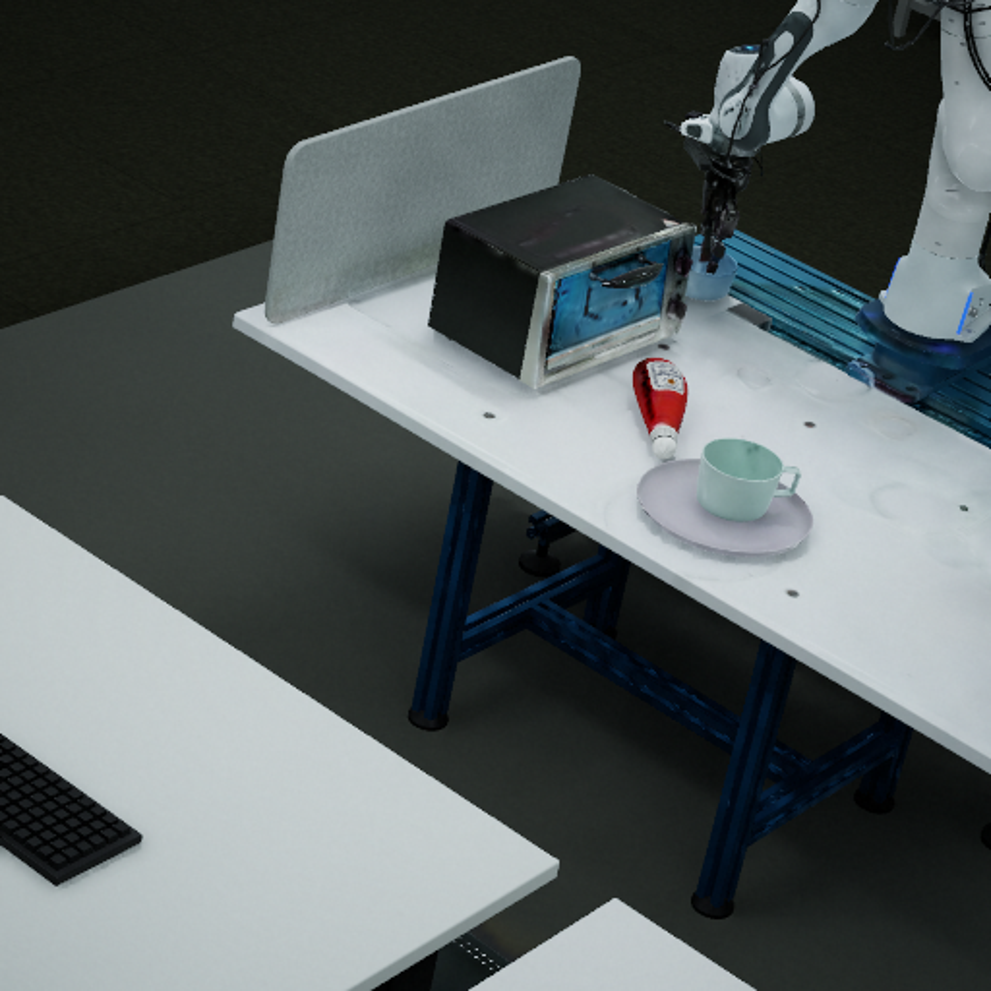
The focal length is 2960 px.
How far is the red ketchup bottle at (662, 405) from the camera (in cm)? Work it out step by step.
Actual span ~ 8.2 cm
Endpoints: (640, 413), (687, 398)
Span in pixels = sqrt((687 - 640)**2 + (413 - 398)**2) = 49 px
Depth = focal length * actual span / span in pixels = 2960 * 8.2 / 49 = 495.3 cm
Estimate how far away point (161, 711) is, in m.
3.53
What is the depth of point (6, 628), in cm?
362.9
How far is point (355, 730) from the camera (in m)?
3.57
